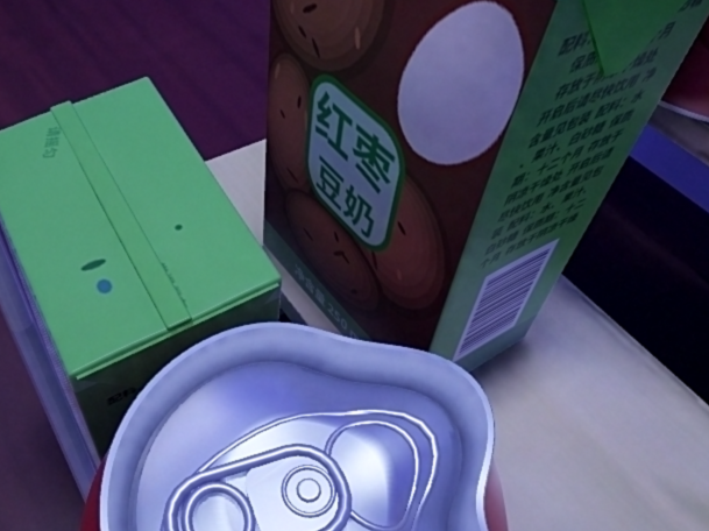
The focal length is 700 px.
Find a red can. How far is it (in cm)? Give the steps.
Location: (267, 510)
Edges: (80, 530), (509, 530)
Size in the image = 509 - 80 = 429 px
True size ~ 6.1 cm
Distance = focal length * true size / size in the image = 700 * 6.1 / 429 = 10.0 cm
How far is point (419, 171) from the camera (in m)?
0.119
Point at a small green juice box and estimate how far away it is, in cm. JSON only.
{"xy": [82, 252], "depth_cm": 12.8}
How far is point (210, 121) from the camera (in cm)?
31.7
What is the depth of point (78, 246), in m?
0.129
